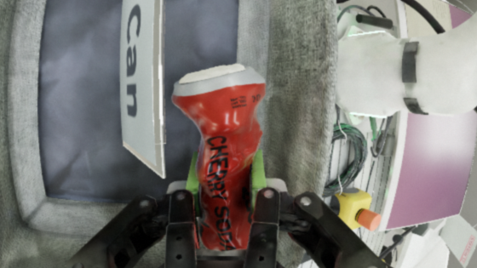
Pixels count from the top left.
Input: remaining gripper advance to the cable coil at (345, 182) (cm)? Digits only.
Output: 19.5
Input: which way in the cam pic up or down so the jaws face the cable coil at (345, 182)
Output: down
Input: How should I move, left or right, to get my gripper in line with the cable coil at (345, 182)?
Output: right
